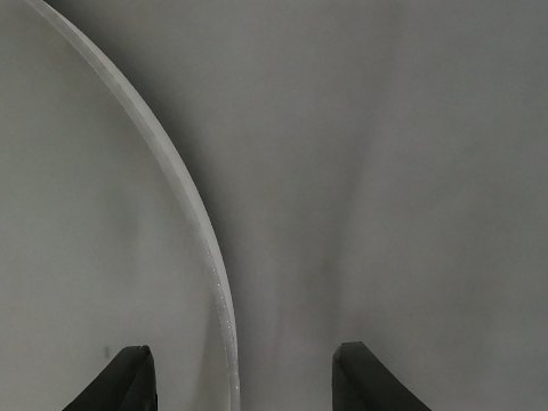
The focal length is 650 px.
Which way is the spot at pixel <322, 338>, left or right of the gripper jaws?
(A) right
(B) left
A
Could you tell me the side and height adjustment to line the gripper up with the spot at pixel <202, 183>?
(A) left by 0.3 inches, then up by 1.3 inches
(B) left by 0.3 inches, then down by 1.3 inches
A
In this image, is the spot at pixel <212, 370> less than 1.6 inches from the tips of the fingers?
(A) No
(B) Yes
B
